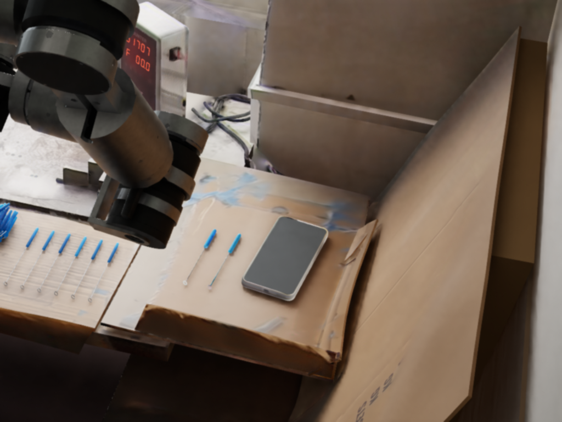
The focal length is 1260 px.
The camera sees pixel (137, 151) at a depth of 4.2 feet.
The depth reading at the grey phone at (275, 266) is 5.8 feet.
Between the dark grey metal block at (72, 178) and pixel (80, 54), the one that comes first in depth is pixel (80, 54).
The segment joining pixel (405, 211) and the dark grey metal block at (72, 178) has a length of 1.7 feet.
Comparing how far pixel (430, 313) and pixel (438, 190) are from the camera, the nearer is pixel (430, 313).
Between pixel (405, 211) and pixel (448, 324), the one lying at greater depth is pixel (405, 211).
